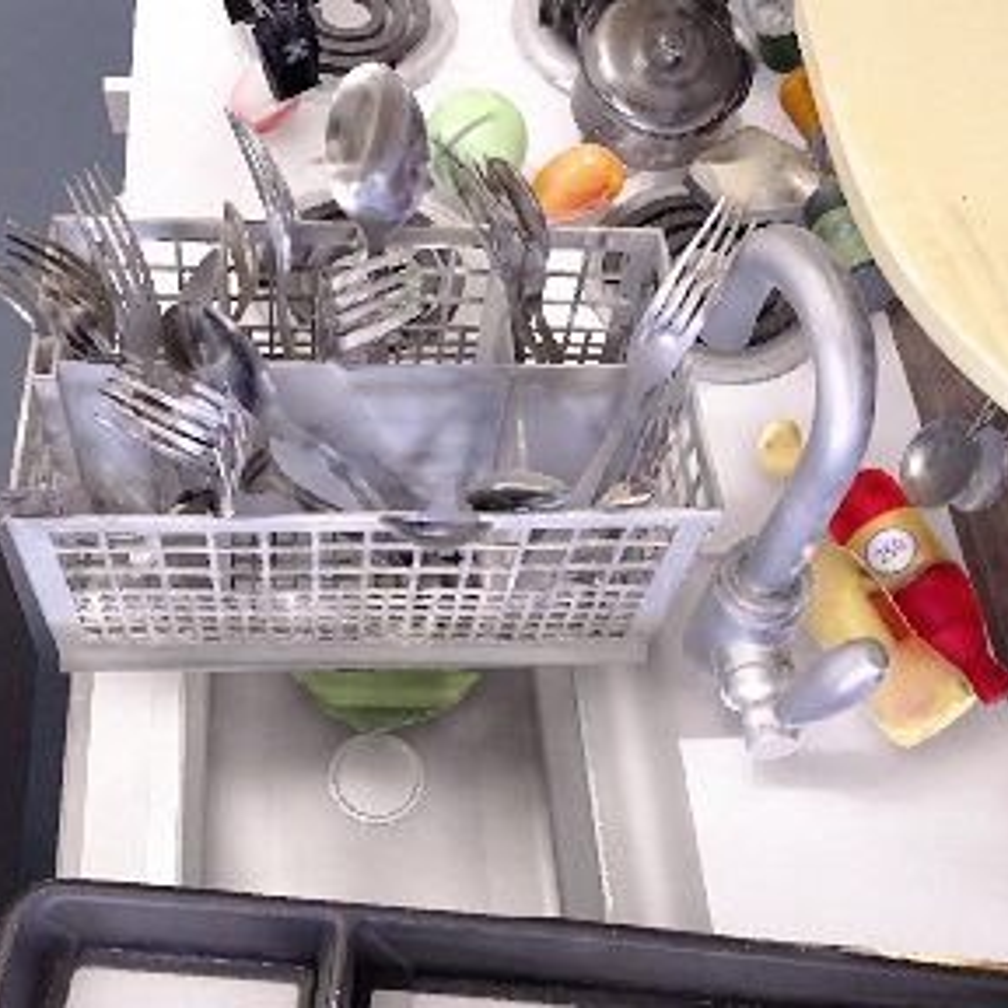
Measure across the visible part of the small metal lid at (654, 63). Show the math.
True span: about 8.0 cm
Endpoints: (584, 63), (742, 63)
Span in the image = 742 - 584 = 158 px
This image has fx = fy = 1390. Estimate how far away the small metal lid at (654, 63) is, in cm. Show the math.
Depth = focal length * true span / span in the image = 1390 * 8.0 / 158 = 70.4 cm
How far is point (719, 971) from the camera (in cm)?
48.4
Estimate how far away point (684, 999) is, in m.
0.498
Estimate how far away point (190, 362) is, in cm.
48.1
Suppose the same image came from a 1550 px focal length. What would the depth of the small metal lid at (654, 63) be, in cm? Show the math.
Depth = focal length * true span / span in the image = 1550 * 8.0 / 158 = 78.5 cm
